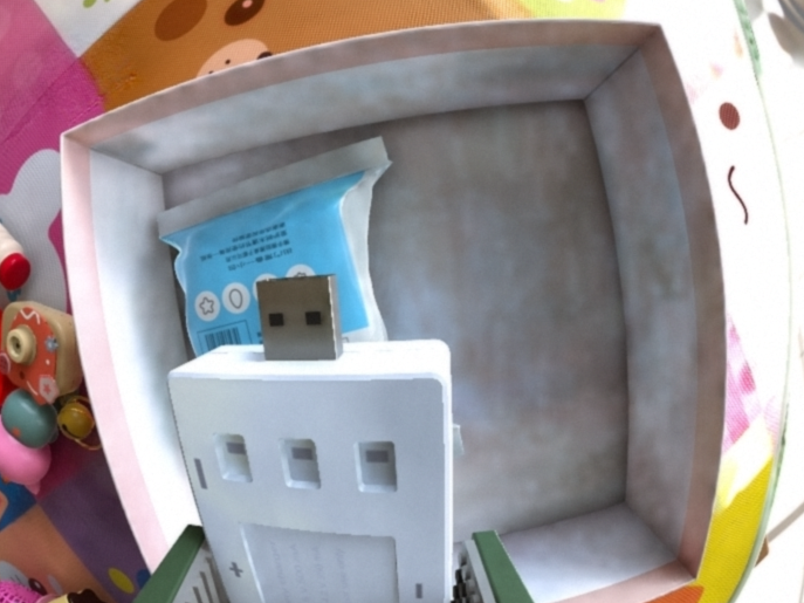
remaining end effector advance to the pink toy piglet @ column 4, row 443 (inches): 3.2
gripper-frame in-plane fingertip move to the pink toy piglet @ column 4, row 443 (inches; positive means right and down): [-7.4, 1.3]
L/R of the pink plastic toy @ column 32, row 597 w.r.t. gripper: left
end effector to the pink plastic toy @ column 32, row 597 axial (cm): 9.2
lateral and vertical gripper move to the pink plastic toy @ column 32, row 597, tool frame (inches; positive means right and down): [-9.7, 7.4]
